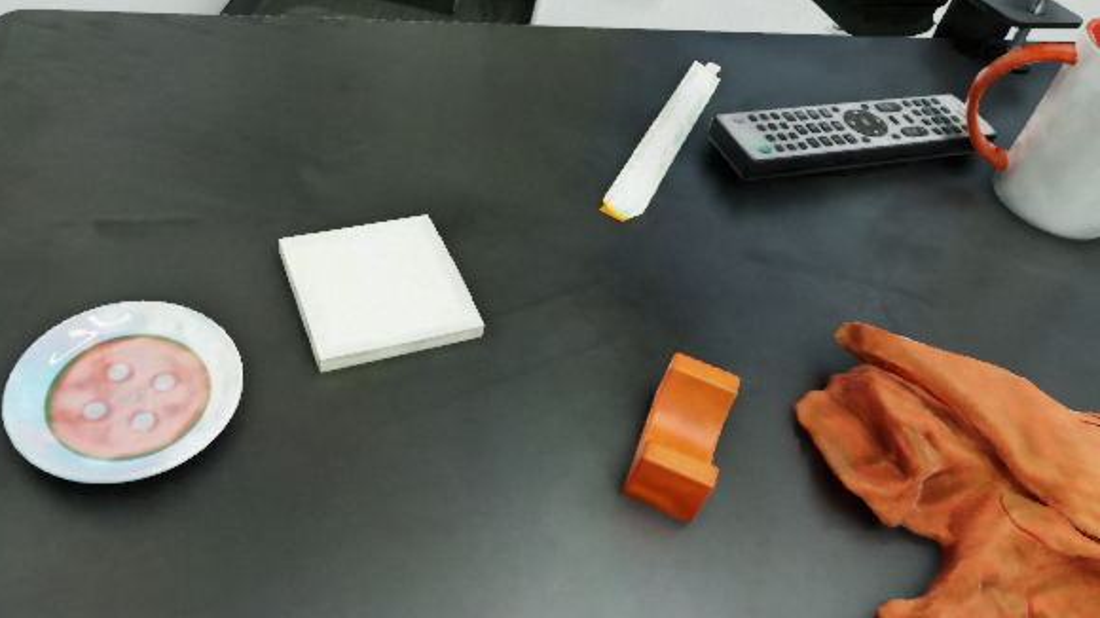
How wide must the gripper open to fit around the orange block?
3.1 cm
How wide does the white notepad measure?
7.8 cm
Which sits further from the lens, the small white red dish or the long white strip?
the long white strip
Need the closer of the silver black remote and the white notepad to the camera.
the white notepad
Looking at this photo, what's the depth of the white red mug at pixel <1047, 186>?
50.9 cm
Length of the orange block (longest side)?
6.6 cm
Distance from the white notepad at pixel <393, 275> to the small white red dish at pixel <93, 404>?
13.9 cm
